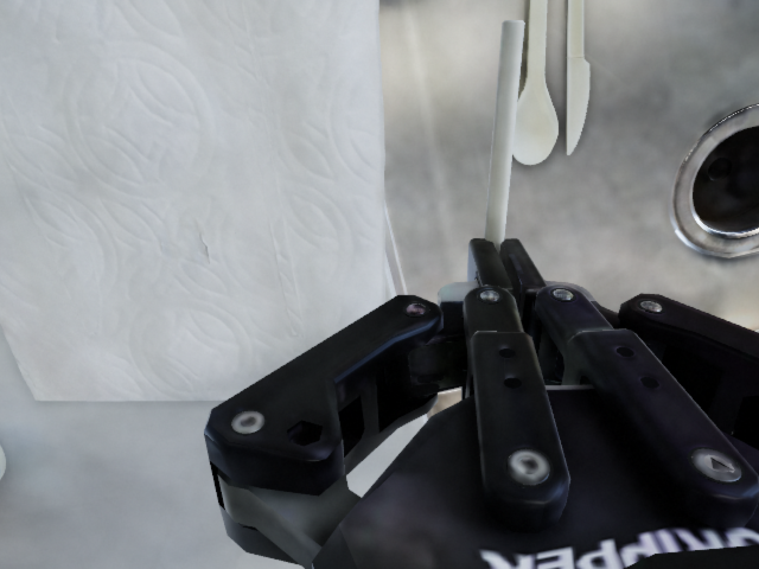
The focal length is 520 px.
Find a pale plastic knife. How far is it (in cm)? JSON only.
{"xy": [575, 123], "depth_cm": 37.2}
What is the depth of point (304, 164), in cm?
21.0
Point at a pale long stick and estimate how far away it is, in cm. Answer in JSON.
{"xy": [508, 119], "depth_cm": 14.3}
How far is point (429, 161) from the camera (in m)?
0.38
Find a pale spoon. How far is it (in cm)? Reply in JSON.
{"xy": [531, 140], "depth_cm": 37.6}
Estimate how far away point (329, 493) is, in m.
0.08
